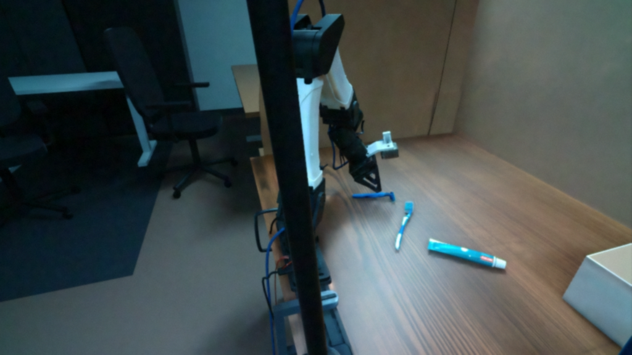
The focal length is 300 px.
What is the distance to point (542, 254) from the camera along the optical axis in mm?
638

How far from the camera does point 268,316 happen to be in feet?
4.442

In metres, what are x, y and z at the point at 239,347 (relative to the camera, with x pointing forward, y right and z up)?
(1.232, -0.312, -0.691)

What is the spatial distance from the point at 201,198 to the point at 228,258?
70.4cm

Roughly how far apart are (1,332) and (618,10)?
2362 millimetres

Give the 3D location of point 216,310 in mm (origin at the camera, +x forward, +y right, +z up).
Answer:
(1385, -453, -608)

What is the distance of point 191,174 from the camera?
91.50 inches

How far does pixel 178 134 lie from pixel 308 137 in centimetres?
181.2

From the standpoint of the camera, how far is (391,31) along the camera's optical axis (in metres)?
1.012

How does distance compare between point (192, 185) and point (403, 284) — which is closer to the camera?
point (403, 284)

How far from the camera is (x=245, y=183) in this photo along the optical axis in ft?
7.841

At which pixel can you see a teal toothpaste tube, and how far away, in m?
(462, 253), 0.619 m

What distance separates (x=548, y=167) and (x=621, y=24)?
37.5 cm

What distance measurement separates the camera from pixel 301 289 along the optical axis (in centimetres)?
30.1

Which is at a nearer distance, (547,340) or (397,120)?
(547,340)

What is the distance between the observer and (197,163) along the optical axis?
94.39 inches

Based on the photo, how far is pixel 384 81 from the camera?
1.088 m

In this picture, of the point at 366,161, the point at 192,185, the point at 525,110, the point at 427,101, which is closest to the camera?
the point at 366,161
